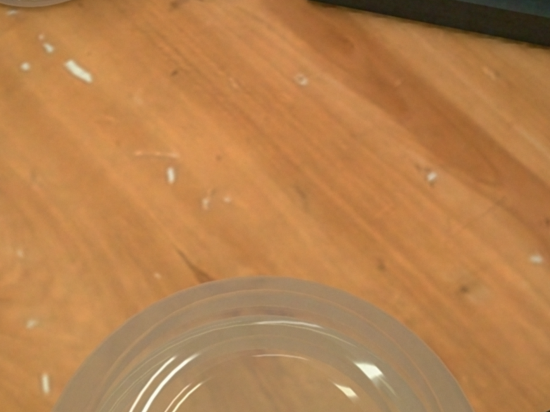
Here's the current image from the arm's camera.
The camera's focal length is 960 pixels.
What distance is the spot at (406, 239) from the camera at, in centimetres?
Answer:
21.3 cm.
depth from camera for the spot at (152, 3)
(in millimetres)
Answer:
247 mm.
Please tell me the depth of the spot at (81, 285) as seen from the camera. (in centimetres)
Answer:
20.7 cm.
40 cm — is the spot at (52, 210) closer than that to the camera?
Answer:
Yes.
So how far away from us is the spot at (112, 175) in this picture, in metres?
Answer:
0.221 m.
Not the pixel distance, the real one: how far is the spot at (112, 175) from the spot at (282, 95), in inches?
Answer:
1.8 in.
